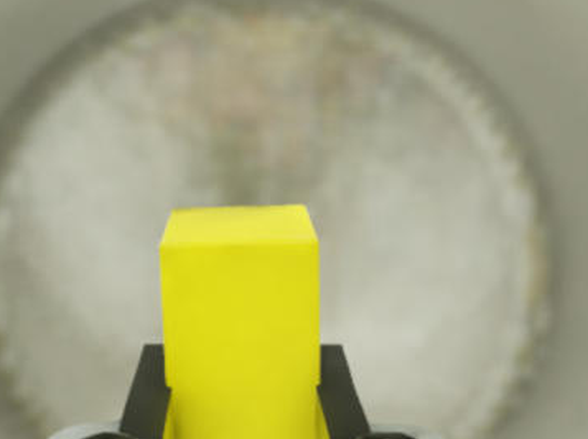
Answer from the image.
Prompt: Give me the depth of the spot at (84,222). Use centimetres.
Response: Roughly 21.3 cm.

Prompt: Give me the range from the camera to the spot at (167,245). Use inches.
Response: I'd estimate 5.0 in.

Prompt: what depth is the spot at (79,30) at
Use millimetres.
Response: It's 191 mm away.

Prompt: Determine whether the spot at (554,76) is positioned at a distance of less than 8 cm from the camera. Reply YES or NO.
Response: NO

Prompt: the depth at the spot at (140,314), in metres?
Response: 0.220 m.

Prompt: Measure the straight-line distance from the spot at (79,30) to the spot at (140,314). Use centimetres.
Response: Roughly 7.9 cm.

